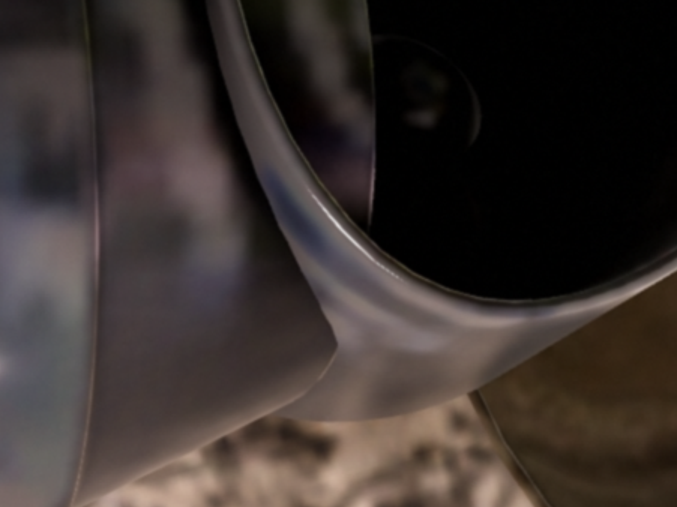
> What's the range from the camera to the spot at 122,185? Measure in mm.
Close to 125 millimeters.
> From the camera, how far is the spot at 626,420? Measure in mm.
372 millimeters, roughly.
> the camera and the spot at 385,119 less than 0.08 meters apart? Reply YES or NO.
NO
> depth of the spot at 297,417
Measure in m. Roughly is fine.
Approximately 0.18 meters.
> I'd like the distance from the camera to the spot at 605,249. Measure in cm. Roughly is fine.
Around 19 centimeters.
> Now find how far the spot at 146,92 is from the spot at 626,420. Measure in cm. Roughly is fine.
They're about 27 centimeters apart.
